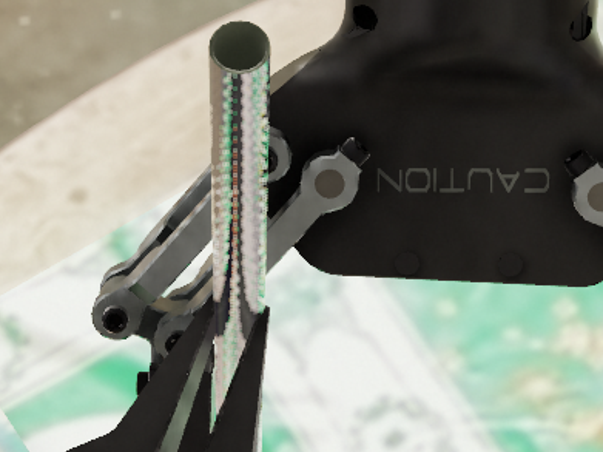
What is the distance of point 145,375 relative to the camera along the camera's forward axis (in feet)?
1.683

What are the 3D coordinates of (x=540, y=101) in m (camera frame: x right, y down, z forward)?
(0.046, -0.024, 0.486)

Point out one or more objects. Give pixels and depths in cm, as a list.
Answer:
- rod [245, 215]: 34.1 cm

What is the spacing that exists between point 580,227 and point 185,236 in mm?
76

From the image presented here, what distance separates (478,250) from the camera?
0.494 meters

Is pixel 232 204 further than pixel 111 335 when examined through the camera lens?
No

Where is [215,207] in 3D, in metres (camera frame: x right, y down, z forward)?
(-0.012, -0.002, 0.343)

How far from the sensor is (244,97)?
31.1 centimetres

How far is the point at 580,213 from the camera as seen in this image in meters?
0.486

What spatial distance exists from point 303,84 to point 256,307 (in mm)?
125

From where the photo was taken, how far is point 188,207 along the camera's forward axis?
518 mm

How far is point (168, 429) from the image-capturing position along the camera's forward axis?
36.3 cm

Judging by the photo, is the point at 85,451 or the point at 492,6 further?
the point at 492,6

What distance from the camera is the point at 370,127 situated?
489 millimetres

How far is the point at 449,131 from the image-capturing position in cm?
48.8

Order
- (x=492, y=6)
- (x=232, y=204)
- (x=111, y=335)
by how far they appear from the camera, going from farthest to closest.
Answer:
(x=111, y=335) → (x=492, y=6) → (x=232, y=204)

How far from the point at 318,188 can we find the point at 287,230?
0.033ft

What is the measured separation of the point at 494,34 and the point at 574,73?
21 millimetres
